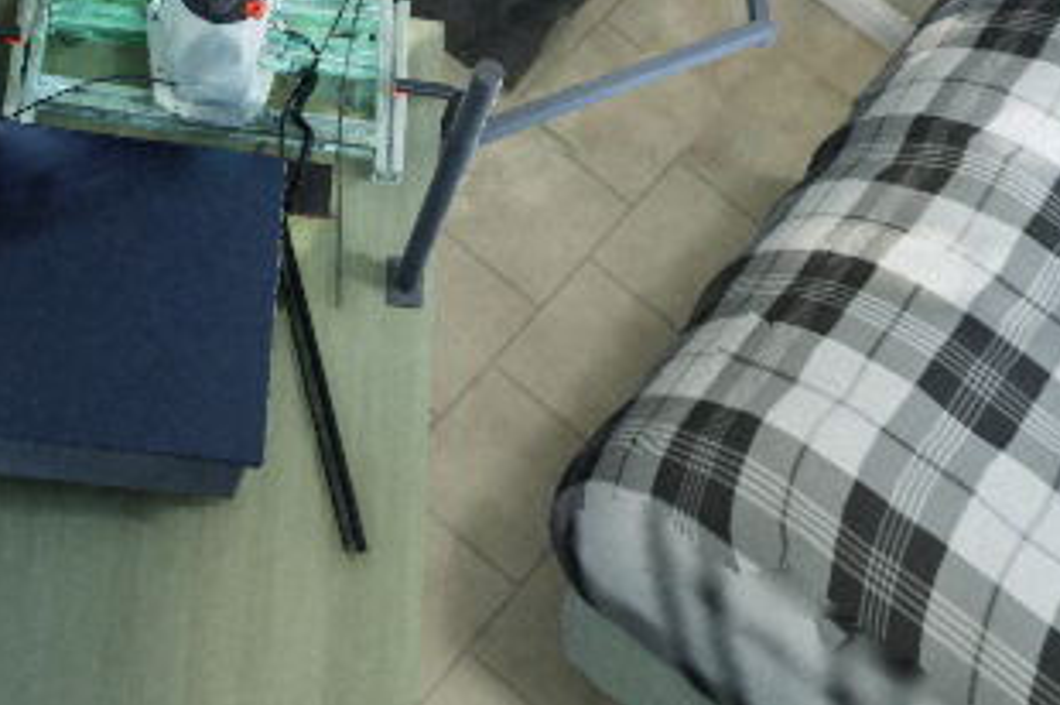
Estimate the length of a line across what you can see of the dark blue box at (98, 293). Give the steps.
Actual span ≈ 40.8 cm
Opposite edges: (72, 481), (121, 137)
Apparent span = √((121 - 72)² + (481 - 137)²) = 347 px
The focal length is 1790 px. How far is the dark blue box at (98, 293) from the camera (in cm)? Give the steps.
Distance from the camera = focal length × actual span / apparent span = 1790 × 40.8 / 347 = 210.5 cm
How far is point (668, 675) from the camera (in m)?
2.750
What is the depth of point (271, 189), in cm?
211.9
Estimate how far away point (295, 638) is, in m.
2.107
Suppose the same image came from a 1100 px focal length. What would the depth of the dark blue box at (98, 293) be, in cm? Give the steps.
Distance from the camera = focal length × actual span / apparent span = 1100 × 40.8 / 347 = 129.3 cm
